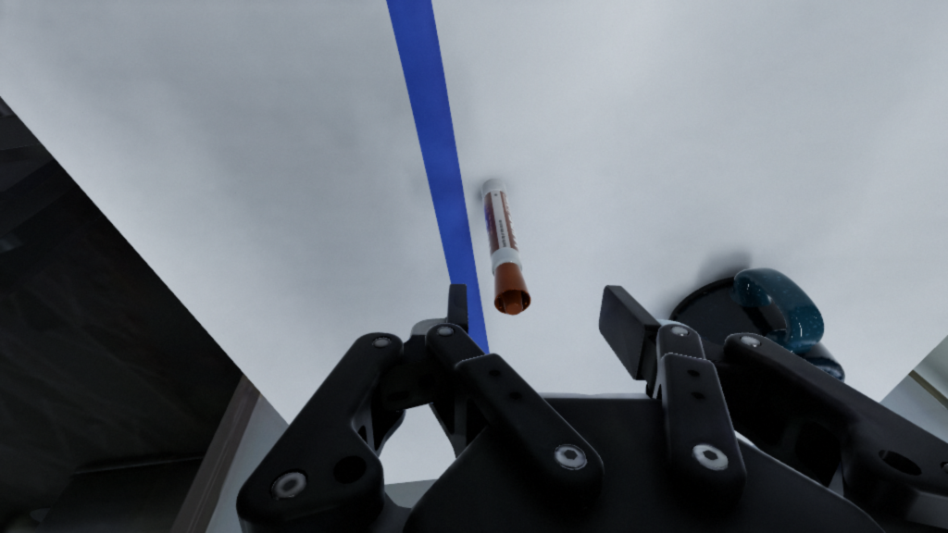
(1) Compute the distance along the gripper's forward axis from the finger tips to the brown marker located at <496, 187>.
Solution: 0.117 m
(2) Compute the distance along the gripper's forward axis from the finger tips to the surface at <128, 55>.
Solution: 0.103 m
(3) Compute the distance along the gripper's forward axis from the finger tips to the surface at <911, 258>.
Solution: 0.161 m
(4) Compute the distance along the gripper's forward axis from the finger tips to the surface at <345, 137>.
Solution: 0.119 m
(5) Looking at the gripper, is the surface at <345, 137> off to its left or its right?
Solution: left
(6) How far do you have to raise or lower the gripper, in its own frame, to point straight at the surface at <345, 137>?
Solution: 0.065 m up
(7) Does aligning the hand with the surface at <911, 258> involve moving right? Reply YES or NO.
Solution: YES
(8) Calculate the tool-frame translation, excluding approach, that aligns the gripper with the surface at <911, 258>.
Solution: 0.375 m right, then 0.041 m down
